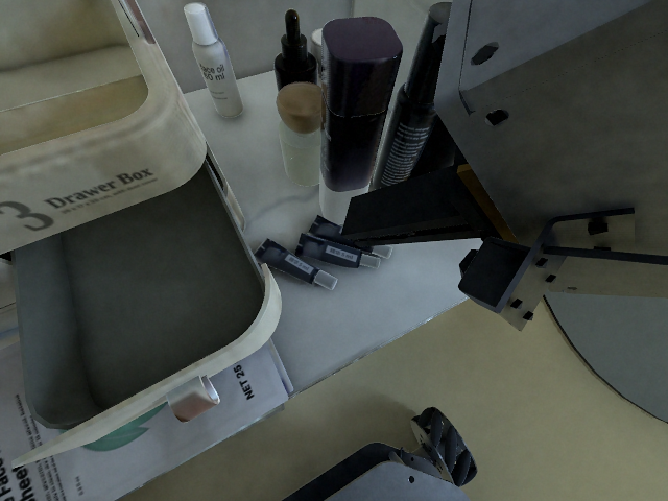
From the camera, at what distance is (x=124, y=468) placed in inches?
6.71

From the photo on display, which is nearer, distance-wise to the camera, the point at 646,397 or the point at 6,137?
the point at 6,137

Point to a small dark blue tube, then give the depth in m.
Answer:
[288, 266], 0.250 m

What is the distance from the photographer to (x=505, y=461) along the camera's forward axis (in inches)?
32.40

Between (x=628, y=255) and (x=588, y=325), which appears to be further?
(x=588, y=325)

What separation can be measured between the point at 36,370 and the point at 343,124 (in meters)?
0.215

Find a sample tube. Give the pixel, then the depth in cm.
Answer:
[306, 241], 26.4 cm

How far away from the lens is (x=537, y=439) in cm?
85.1

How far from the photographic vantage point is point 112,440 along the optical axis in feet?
0.569

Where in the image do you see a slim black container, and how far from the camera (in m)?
(405, 113), 0.206 m

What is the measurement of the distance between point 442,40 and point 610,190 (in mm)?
61

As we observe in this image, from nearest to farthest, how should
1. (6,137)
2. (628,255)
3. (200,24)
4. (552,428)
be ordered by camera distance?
1. (628,255)
2. (6,137)
3. (200,24)
4. (552,428)

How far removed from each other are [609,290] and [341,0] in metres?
0.452

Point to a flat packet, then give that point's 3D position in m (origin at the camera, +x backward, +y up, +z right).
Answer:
[272,348], at (-0.203, -0.075, -0.047)

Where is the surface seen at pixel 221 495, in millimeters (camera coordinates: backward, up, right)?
(-759, -709, -325)

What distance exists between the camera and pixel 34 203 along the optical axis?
133 millimetres

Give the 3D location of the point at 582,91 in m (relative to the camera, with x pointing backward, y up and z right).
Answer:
(-0.049, 0.030, 0.047)

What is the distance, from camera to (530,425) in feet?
2.843

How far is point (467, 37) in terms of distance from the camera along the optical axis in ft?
0.204

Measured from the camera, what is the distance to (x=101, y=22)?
7.99 inches

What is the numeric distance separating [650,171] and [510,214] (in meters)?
0.032
